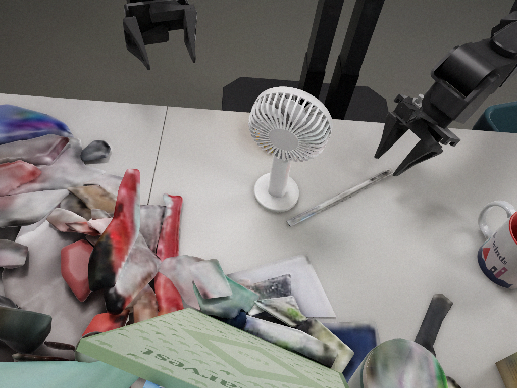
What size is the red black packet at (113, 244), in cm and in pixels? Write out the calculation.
Physical size ≈ 14.8 cm
Endpoints: (94, 291), (139, 185)
Size in the image = √((139 − 94)² + (291 − 185)²) = 115 px
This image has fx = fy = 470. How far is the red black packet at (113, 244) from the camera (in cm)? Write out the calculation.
Depth = focal length × physical size ÷ size in the image = 470 × 14.8 ÷ 115 = 60.5 cm
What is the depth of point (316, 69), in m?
1.27
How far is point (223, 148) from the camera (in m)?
0.79
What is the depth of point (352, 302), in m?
0.66
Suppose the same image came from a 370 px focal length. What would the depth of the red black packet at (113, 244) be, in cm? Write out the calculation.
Depth = focal length × physical size ÷ size in the image = 370 × 14.8 ÷ 115 = 47.6 cm
